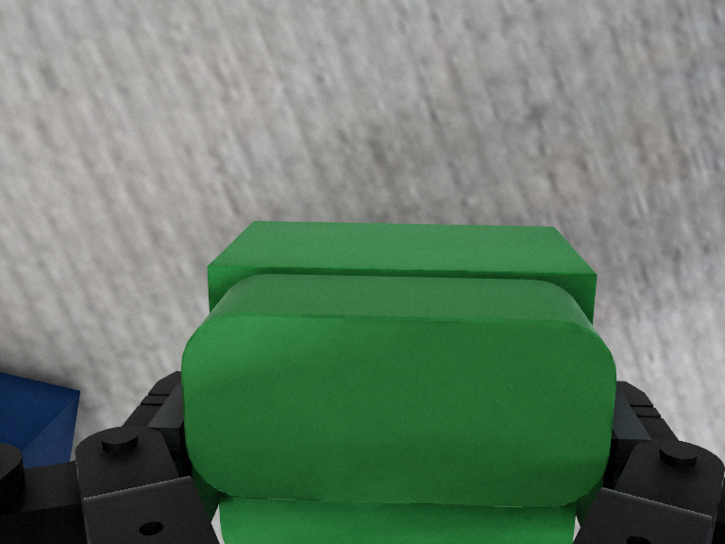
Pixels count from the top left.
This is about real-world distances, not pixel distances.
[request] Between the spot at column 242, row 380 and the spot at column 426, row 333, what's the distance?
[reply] 0.026 metres
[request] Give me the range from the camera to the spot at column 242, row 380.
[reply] 0.106 metres
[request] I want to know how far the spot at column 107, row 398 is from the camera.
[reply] 0.217 metres
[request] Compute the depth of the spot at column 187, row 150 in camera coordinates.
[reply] 0.197 metres
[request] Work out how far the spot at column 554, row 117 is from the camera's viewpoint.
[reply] 0.191 metres
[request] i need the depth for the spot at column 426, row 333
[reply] 0.103 metres
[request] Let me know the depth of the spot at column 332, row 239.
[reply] 0.143 metres
